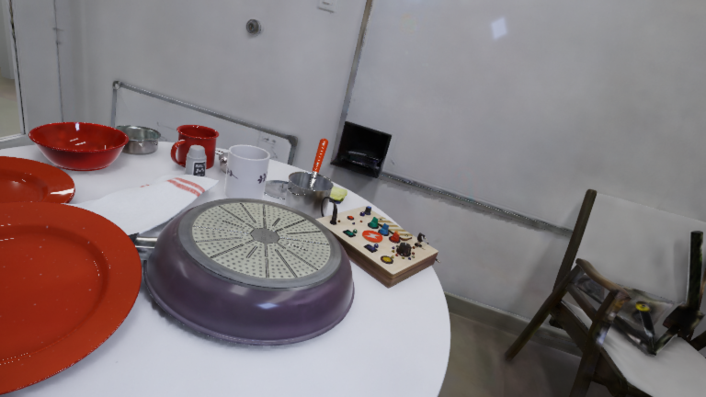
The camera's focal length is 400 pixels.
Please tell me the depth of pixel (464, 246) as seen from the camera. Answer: 5.7ft.
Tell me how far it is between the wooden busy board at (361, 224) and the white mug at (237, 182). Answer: 0.9ft.
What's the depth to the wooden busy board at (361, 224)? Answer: 2.6ft.
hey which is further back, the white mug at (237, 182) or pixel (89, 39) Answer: Pixel (89, 39).
